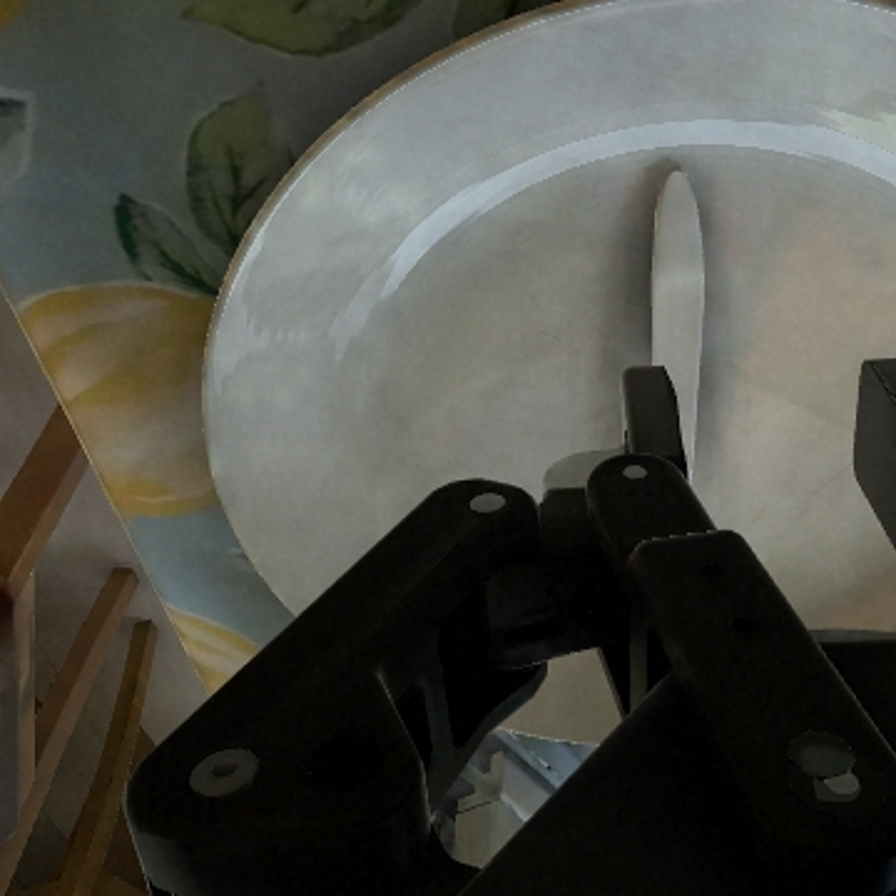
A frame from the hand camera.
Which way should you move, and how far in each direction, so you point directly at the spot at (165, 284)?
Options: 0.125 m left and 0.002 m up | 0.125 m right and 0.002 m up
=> 0.125 m left and 0.002 m up
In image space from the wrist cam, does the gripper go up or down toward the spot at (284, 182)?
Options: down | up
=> up
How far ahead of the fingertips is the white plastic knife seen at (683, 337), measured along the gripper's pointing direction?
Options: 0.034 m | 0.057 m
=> 0.057 m
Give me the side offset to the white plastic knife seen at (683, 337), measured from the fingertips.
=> 0.007 m left
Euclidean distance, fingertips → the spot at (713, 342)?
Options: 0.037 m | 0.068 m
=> 0.068 m
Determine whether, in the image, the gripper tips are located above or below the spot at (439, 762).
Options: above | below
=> above
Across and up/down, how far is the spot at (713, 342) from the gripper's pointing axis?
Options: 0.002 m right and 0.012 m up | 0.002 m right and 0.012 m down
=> 0.002 m right and 0.012 m down
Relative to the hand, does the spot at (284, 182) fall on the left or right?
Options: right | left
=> left
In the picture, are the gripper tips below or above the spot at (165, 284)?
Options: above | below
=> below
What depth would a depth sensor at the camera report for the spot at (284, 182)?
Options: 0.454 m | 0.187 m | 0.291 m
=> 0.187 m
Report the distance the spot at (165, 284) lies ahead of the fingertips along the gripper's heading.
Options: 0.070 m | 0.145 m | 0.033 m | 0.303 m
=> 0.070 m
